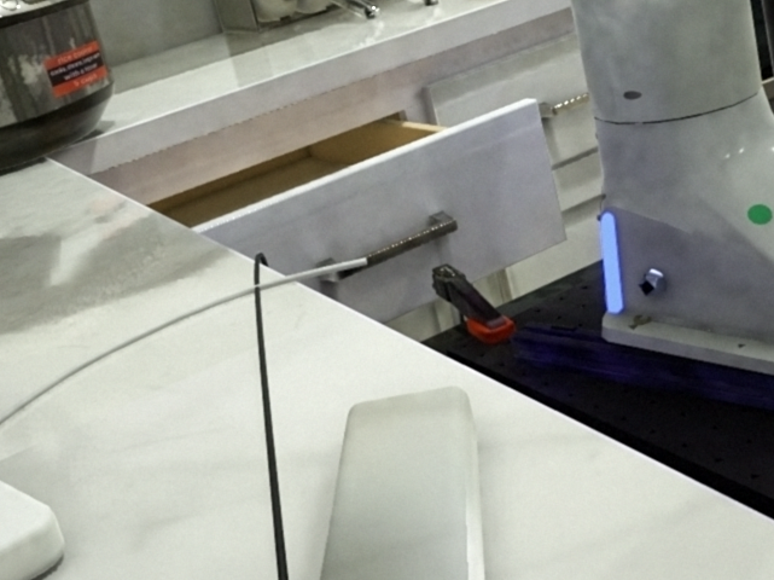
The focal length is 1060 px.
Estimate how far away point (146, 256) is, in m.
0.643
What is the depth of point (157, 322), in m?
0.527
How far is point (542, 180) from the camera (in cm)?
112.5
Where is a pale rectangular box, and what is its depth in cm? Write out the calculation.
Location: (419, 488)
Endpoints: (330, 511), (480, 511)
Size in the image = 480 − 330 = 150 px
Physical size ≈ 4.0 cm
Depth = focal length × physical size / size in the image = 1060 × 4.0 / 150 = 28.3 cm
